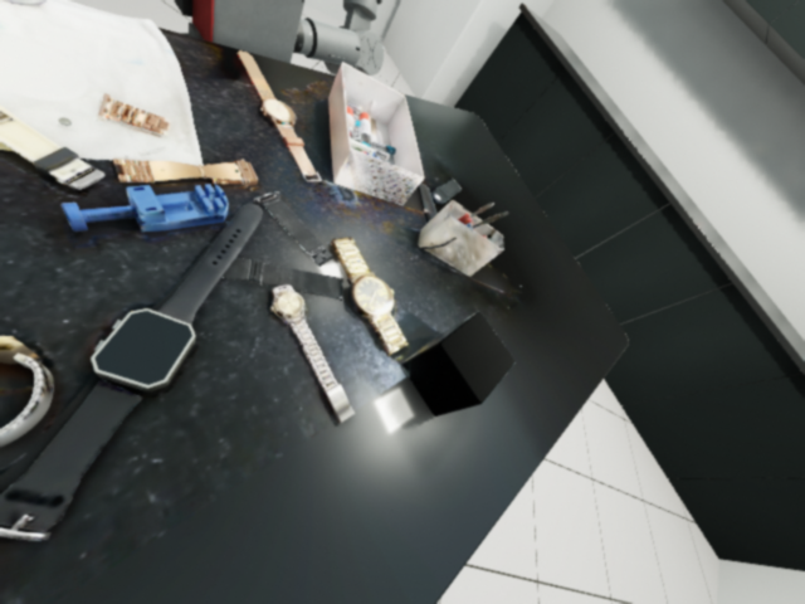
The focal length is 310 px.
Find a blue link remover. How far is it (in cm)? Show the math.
Location: (175, 213)
Endpoints: (144, 184), (145, 231)
Span in the image = √((145 − 144)² + (231 − 184)²) = 47 px
Physical span ≈ 3.4 cm
Depth = focal length × physical span / span in the image = 310 × 3.4 / 47 = 22.4 cm
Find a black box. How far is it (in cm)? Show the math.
Location: (477, 350)
Endpoints: (420, 396), (501, 341)
Span in the image = √((501 − 420)² + (396 − 341)²) = 98 px
Physical span ≈ 9.5 cm
Depth = focal length × physical span / span in the image = 310 × 9.5 / 98 = 30.1 cm
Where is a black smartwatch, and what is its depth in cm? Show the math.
Location: (156, 350)
Endpoints: (96, 345), (154, 390)
Span in the image = √((154 − 96)² + (390 − 345)²) = 73 px
Physical span ≈ 4.3 cm
Depth = focal length × physical span / span in the image = 310 × 4.3 / 73 = 18.3 cm
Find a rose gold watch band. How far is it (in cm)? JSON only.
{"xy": [245, 175], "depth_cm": 29.7}
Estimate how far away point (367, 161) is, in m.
0.35
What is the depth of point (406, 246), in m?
0.39
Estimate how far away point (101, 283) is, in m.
0.21
